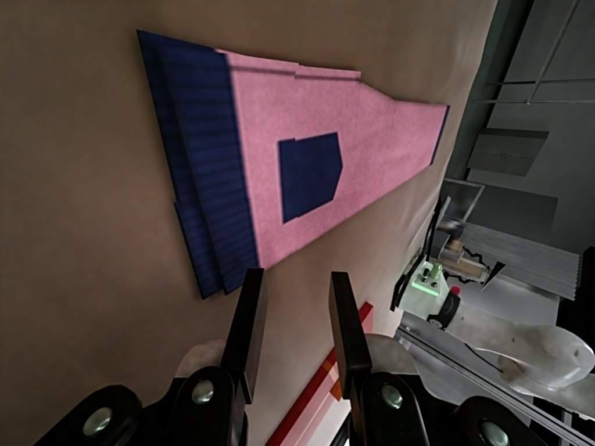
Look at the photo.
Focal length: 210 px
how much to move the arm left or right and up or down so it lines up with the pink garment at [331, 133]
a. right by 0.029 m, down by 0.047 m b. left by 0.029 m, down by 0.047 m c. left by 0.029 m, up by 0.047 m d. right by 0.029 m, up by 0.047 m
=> d. right by 0.029 m, up by 0.047 m
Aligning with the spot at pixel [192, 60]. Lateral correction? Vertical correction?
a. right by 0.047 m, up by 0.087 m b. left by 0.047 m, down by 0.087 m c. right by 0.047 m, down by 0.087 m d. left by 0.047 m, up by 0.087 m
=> d. left by 0.047 m, up by 0.087 m
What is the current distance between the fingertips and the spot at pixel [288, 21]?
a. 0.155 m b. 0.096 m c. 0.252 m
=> a. 0.155 m
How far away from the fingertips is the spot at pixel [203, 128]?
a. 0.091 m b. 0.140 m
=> a. 0.091 m
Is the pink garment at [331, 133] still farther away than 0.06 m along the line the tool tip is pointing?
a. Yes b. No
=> a. Yes
